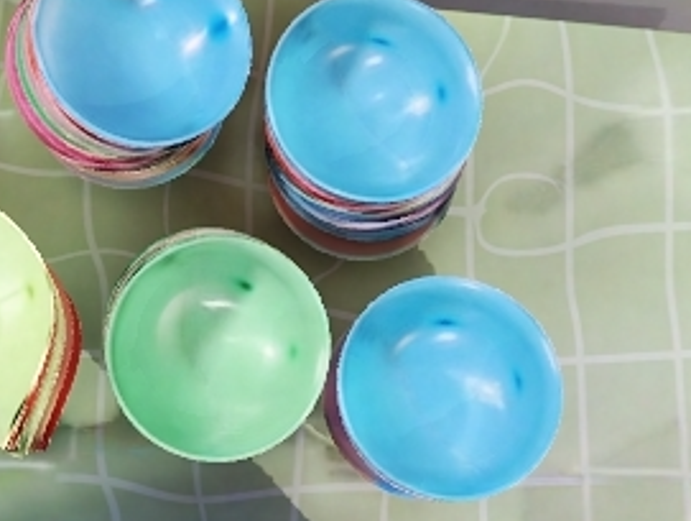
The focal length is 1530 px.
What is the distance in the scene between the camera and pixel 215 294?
1.826ft

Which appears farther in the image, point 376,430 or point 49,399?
point 49,399

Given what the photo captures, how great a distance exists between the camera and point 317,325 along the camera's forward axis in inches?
21.50

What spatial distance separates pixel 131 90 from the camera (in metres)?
0.544

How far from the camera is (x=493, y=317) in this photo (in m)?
0.547

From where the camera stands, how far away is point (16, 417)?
0.522m

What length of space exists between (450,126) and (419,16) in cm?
4.1

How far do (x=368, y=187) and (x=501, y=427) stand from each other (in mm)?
96

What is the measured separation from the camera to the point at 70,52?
0.536 metres

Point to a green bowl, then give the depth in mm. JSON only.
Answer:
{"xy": [228, 392], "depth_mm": 561}

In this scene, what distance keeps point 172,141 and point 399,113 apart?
0.089 meters

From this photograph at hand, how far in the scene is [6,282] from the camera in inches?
21.43

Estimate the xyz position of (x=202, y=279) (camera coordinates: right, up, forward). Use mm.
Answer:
(-51, -7, 554)

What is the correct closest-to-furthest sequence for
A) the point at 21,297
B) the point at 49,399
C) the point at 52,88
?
the point at 52,88 < the point at 21,297 < the point at 49,399

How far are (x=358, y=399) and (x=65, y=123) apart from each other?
13.9 cm

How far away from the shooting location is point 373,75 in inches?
22.11

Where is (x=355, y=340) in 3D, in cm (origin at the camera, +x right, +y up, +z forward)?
(0.3, -2.8, 53.6)
